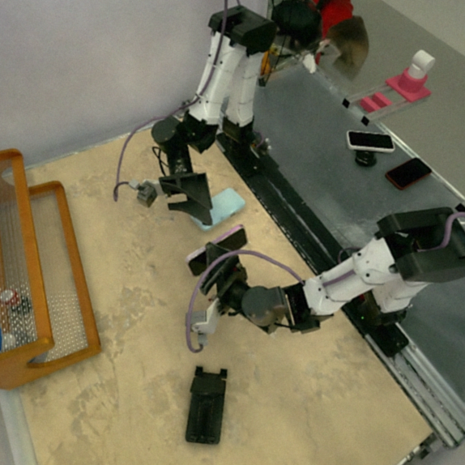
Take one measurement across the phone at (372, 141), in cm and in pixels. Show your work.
Physical span ≈ 15.5 cm
Edge pixels: (346, 139), (393, 143)
Span in the image = √((393 - 346)² + (143 - 139)²) = 47 px
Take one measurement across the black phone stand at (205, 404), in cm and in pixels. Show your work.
Physical span ≈ 7.0 cm
Edge pixels: (189, 403), (223, 407)
Span in the image = √((223 - 189)² + (407 - 403)²) = 34 px
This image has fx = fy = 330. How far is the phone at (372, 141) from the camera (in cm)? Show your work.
Depth = focal length · physical span / span in the image = 330 · 15.5 / 47 = 108.8 cm
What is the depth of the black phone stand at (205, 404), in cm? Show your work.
Depth = focal length · physical span / span in the image = 330 · 7.0 / 34 = 67.9 cm
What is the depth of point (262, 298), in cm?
53.8
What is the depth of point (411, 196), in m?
0.99
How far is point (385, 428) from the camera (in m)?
0.68
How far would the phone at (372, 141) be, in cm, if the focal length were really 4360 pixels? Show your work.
Depth = focal length · physical span / span in the image = 4360 · 15.5 / 47 = 1437.9 cm
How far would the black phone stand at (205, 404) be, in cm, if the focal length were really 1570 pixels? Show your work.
Depth = focal length · physical span / span in the image = 1570 · 7.0 / 34 = 323.2 cm
